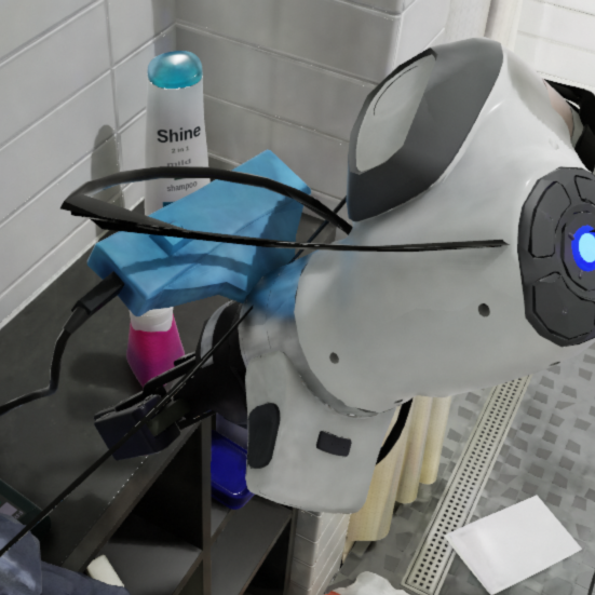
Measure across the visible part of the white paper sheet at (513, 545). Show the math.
Actual size ≈ 14.3 cm
Endpoints: (497, 511), (529, 576)
Size in pixels = √((529 - 497)² + (576 - 511)²) = 72 px
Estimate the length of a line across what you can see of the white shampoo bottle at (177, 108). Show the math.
Actual size ≈ 5.5 cm
Endpoints: (145, 109), (203, 108)
Size in pixels = √((203 - 145)² + (109 - 108)²) = 58 px
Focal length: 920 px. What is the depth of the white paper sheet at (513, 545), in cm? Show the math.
Distance from the camera = focal length × actual size / size in pixels = 920 × 14.3 / 72 = 182.7 cm
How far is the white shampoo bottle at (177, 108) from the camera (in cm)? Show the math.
Distance from the camera = focal length × actual size / size in pixels = 920 × 5.5 / 58 = 87.2 cm
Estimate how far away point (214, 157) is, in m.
1.056
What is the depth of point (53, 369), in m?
0.439
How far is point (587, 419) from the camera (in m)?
2.023
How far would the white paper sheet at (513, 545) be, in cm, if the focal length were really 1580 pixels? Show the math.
Distance from the camera = focal length × actual size / size in pixels = 1580 × 14.3 / 72 = 313.8 cm
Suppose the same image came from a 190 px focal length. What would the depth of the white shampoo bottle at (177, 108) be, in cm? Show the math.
Distance from the camera = focal length × actual size / size in pixels = 190 × 5.5 / 58 = 18.0 cm
